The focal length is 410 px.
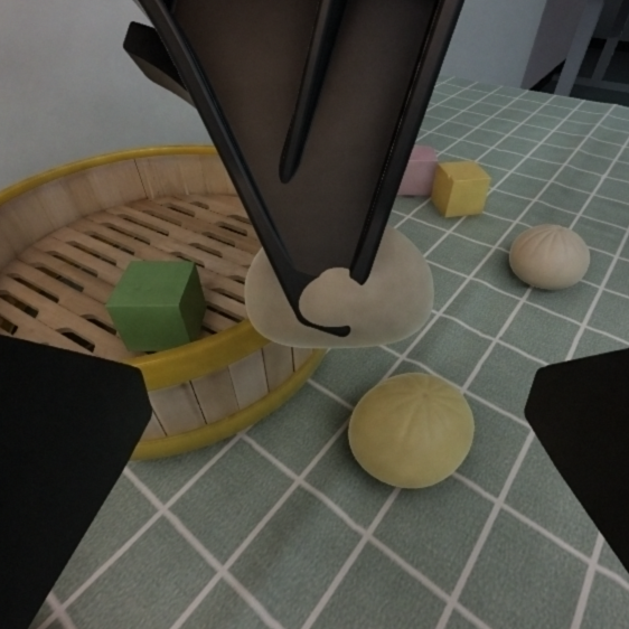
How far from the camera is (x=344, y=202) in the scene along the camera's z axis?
3.51 inches

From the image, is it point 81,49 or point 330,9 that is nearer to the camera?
point 330,9

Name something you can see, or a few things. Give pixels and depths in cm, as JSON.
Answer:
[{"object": "yellow cube", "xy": [456, 199], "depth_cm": 34.0}, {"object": "green cube", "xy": [155, 310], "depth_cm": 19.1}, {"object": "yellow bun", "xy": [407, 425], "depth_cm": 16.9}, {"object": "white bun", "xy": [395, 283], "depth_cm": 9.3}]

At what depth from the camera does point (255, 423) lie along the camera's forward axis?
21.2 centimetres

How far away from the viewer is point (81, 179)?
0.297 meters

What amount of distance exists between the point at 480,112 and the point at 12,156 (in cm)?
52.4

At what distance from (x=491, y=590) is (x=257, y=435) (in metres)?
0.120

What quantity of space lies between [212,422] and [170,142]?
0.334m

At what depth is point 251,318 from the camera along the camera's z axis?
0.349 ft

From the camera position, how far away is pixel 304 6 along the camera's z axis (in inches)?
3.41

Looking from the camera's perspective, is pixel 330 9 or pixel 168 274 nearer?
pixel 330 9

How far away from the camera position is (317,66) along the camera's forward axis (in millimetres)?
81

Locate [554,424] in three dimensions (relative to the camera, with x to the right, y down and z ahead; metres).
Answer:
(0.042, 0.019, 0.069)

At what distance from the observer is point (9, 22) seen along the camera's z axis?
288 mm

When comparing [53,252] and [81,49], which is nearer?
[53,252]

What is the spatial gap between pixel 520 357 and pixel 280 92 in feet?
0.698

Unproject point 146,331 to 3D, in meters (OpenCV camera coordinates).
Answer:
(-0.082, 0.009, 0.201)

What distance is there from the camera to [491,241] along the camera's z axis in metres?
0.326
